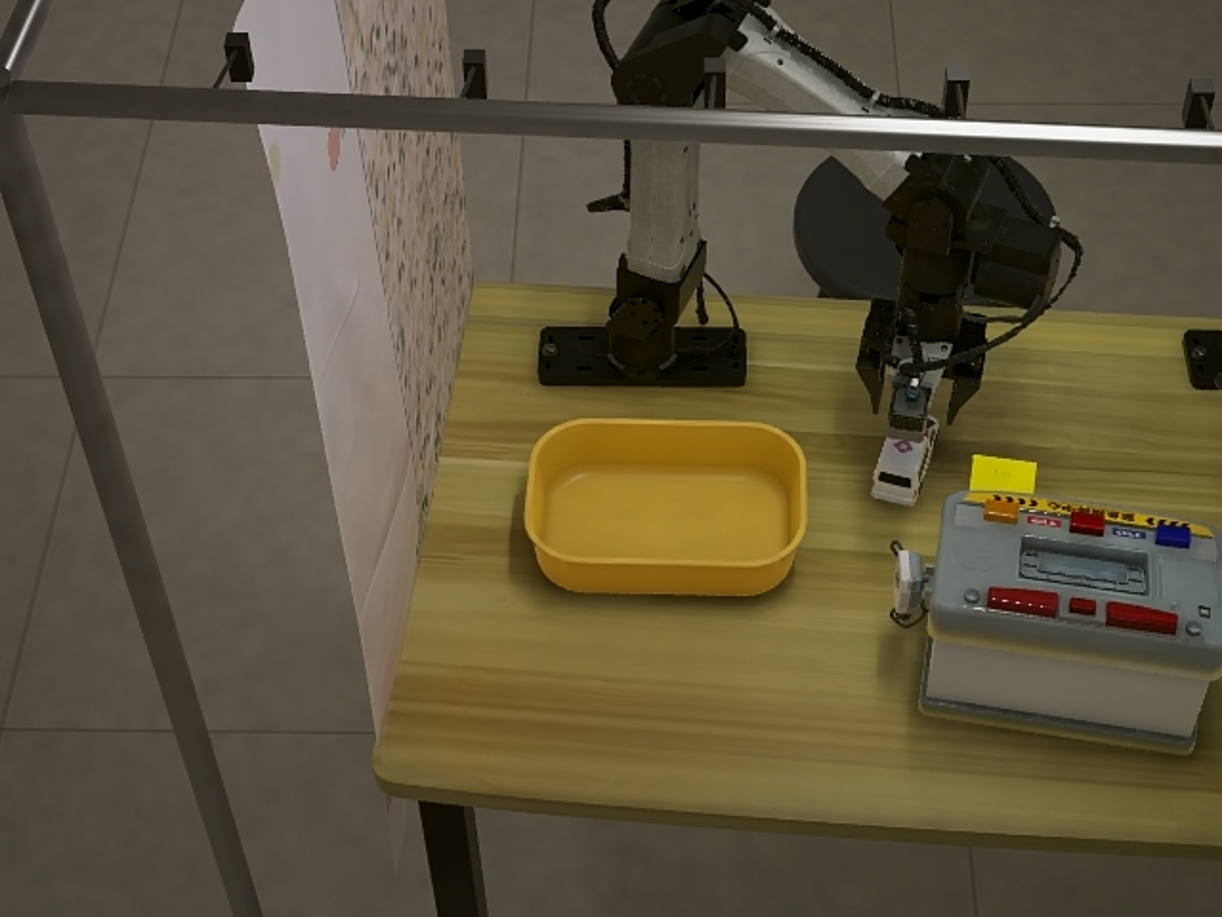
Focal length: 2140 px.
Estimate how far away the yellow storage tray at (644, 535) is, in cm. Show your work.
Physical span: about 24.8 cm
Edges: (525, 504), (807, 510)
Span in pixels = sqrt((807 - 525)^2 + (510 - 504)^2) = 282 px
Distance from the camera = focal length * physical span / span in pixels = 2140 * 24.8 / 282 = 188.2 cm
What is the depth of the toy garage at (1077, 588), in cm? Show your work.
Physical span: about 19.6 cm
Edges: (1055, 735), (1091, 500)
Span in pixels = sqrt((1091 - 1055)^2 + (735 - 500)^2) = 238 px
Distance from the camera = focal length * physical span / span in pixels = 2140 * 19.6 / 238 = 176.2 cm
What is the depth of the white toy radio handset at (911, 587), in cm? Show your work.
Physical span: about 5.2 cm
Edges: (911, 550), (911, 613)
Span in pixels = 613 - 550 = 63 px
Distance from the camera = focal length * physical span / span in pixels = 2140 * 5.2 / 63 = 176.6 cm
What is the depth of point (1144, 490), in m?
1.95
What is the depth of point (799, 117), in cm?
110.5
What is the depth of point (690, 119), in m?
1.11
